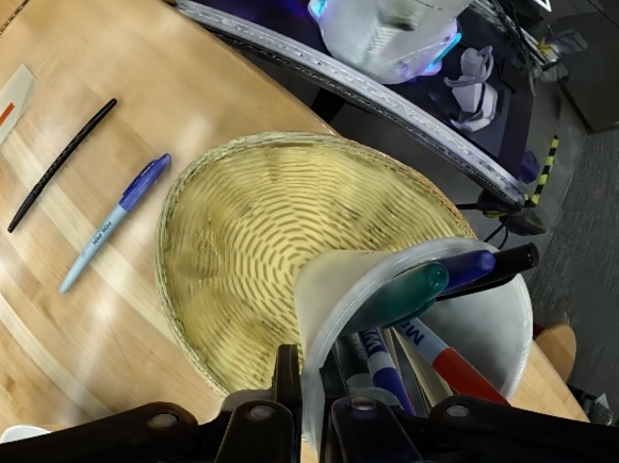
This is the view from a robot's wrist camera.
How far must I push the gripper forward so the fingertips line up with the black pen at column 109, row 105 in millimeters? Use a full sentence.
The fingertips would draw even with the black pen at column 109, row 105 after a forward move of 105 millimetres.

the white packet at column 15, row 88 relative to the jaws, all three axes please
Report lengths in millimeters. Use a full sentence.
The three-part move needed to put the fingertips on the white packet at column 15, row 88 is 270 millimetres left, 177 millimetres up and 95 millimetres forward.

How much left-right adjustment before the fingers are lined up with the black pen at column 109, row 105 in millimeters? Use a full sentence.
To line the gripper up with the black pen at column 109, row 105, it needs to move 148 millimetres left.

